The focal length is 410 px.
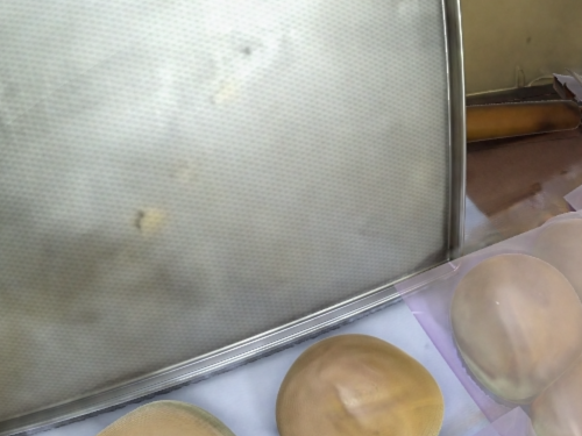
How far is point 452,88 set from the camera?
279 millimetres

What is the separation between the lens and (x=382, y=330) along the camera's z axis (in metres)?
0.305

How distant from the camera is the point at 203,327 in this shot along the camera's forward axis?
0.275m

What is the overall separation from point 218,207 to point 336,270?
103mm

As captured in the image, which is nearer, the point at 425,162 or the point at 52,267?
the point at 52,267

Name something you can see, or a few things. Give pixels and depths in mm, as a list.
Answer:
- golden roll (373, 391): 224 mm
- brown wooden rolling pin (492, 119): 447 mm

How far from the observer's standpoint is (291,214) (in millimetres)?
271

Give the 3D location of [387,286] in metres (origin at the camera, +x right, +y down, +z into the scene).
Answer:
(0.078, 0.056, 0.324)

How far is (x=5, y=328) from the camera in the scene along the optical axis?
0.219m

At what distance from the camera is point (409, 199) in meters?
0.302

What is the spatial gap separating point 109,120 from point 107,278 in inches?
3.81

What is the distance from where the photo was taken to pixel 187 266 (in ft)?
0.841

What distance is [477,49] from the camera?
51.8 cm

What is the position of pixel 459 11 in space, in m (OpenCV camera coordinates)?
(0.117, -0.148, 0.249)

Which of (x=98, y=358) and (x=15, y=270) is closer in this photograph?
(x=15, y=270)

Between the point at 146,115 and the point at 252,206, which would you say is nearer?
the point at 146,115

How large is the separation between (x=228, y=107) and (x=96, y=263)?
12.4cm

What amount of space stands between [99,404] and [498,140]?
20.67 inches
